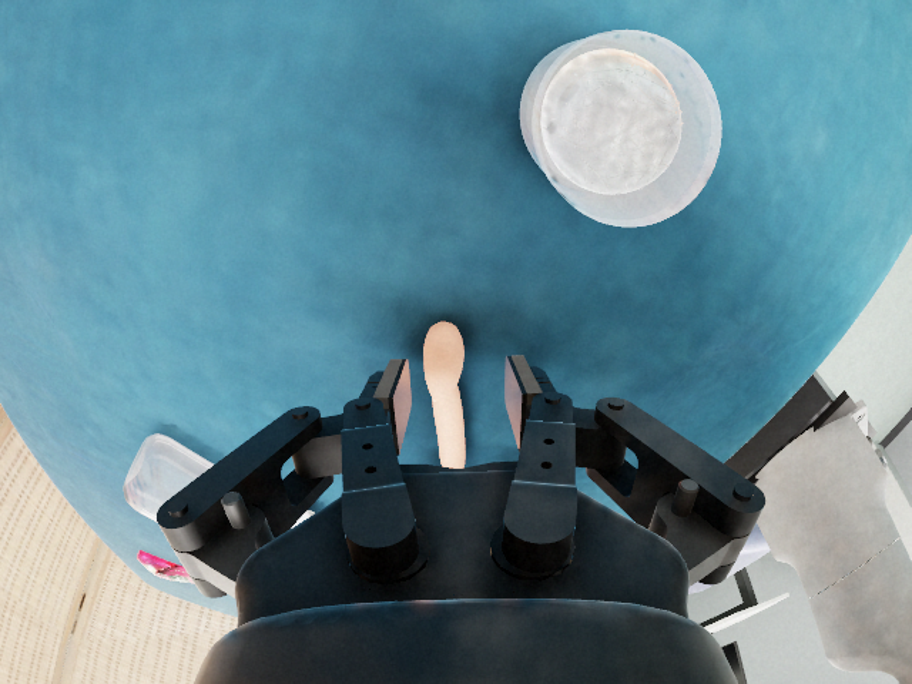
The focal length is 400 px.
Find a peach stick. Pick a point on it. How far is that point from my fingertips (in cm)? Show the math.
Where the fingertips would meet: pixel (457, 385), depth ≈ 15.4 cm
Peach stick: pixel (438, 371), depth ≈ 17.2 cm
Forward = object depth - fingertip depth = 17.2 - 15.4 = 1.8 cm
Right of the fingertips ≈ -0.8 cm
Down from the fingertips ≈ -0.4 cm
Total distance = √(forward² + right² + down²) = √(1.8² + (-0.8)² + (-0.4)²) = 2.0 cm
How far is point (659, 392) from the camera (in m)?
0.211
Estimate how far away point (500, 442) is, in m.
0.232
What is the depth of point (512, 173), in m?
0.135
